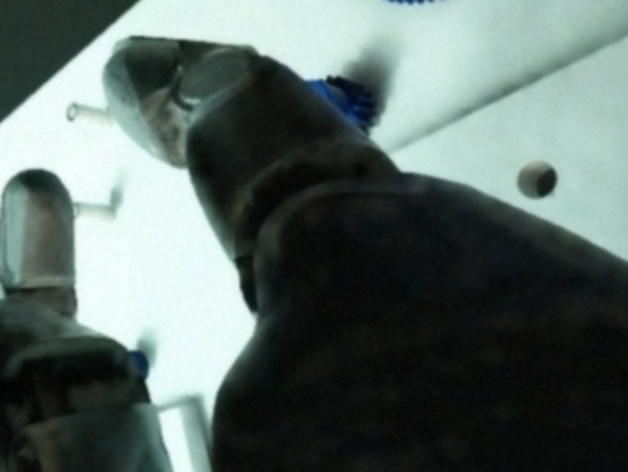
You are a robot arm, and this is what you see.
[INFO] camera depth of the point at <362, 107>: 21.7 centimetres
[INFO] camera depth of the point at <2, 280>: 13.5 centimetres
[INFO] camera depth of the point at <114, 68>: 11.5 centimetres
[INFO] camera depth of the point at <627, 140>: 17.3 centimetres
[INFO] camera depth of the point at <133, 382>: 7.0 centimetres
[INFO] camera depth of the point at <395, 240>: 6.4 centimetres
